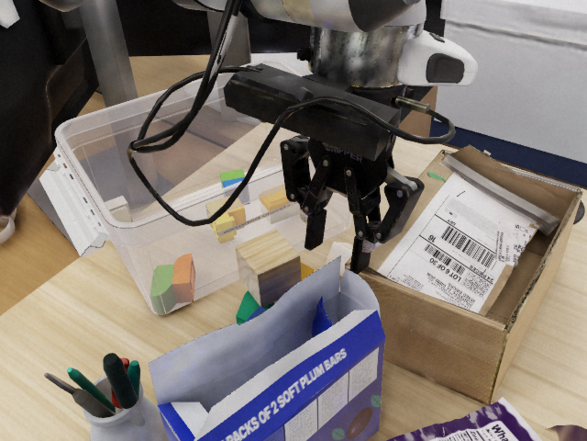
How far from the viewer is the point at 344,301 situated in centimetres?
54.4

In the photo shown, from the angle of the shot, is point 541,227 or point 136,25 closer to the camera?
point 541,227

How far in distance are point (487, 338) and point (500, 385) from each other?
0.096 m

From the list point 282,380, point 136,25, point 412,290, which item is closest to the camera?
point 282,380

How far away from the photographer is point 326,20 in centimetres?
38.2

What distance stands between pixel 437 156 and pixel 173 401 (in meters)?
0.422

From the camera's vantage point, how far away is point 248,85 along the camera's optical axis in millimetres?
456

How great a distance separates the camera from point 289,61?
1.367m

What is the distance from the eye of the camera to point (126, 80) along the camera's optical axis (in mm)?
957

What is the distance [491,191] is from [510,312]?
13.8 centimetres

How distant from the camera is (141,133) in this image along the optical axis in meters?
0.467

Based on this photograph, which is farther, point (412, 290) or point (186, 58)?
point (186, 58)

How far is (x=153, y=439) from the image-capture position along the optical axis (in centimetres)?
52.1

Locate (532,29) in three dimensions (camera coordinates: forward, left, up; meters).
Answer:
(1.027, -0.392, 0.312)

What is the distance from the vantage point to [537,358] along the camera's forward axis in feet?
2.089

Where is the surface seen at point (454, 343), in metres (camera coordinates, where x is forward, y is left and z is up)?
(0.572, -0.147, -0.112)

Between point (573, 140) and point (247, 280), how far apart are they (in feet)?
2.311
